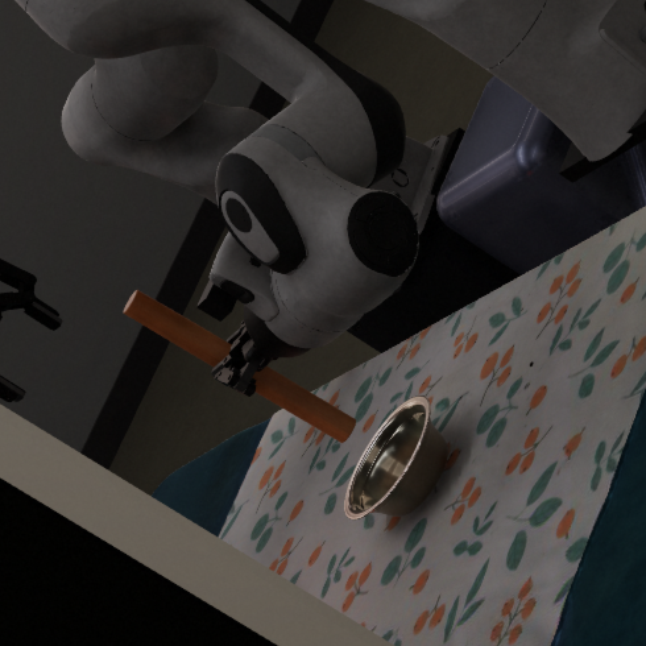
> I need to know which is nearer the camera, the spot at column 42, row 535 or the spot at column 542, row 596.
the spot at column 42, row 535
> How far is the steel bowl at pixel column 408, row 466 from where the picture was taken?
255 cm
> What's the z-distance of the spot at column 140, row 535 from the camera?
151 cm
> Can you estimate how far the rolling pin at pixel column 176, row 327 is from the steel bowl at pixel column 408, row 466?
25 cm
